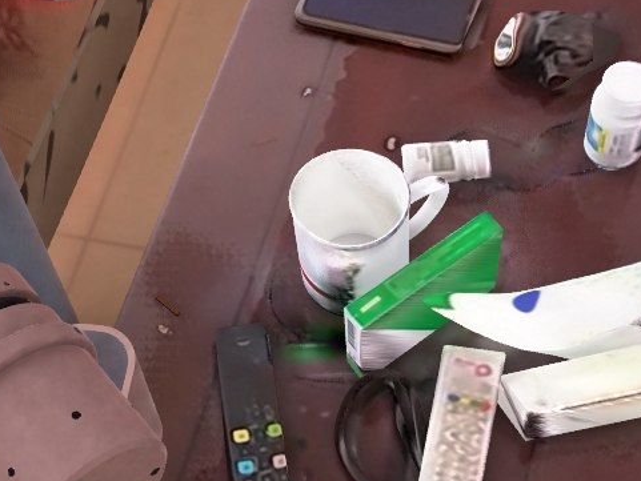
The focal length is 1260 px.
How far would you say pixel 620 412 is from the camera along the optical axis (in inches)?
33.66

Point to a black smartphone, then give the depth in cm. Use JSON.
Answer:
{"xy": [412, 25], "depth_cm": 105.9}

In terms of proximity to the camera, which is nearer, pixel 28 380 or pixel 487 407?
pixel 28 380

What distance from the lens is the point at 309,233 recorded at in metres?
0.846

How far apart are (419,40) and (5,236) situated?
1.330 feet

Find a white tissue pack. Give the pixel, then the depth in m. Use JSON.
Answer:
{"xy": [579, 312], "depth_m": 0.855}

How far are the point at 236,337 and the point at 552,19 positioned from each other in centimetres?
36.9

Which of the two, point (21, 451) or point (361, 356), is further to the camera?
point (361, 356)

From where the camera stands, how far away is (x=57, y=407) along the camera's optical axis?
446mm

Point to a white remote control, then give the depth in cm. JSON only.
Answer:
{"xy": [464, 420], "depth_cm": 84.9}

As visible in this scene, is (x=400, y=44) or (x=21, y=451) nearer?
(x=21, y=451)

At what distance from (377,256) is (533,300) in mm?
109

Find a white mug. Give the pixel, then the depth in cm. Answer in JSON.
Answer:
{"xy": [357, 197], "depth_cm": 92.8}

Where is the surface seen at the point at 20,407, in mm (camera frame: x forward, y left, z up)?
(446, 106, -59)

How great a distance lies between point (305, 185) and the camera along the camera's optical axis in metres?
0.885

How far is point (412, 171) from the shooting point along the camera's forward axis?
95.8 centimetres

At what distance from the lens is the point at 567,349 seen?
2.777ft

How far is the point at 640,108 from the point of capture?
92.4 centimetres

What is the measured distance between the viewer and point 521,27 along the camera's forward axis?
1015 millimetres

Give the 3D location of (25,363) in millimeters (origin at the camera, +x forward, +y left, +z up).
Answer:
(456, 106, -44)

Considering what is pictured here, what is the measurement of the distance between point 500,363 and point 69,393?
477 millimetres
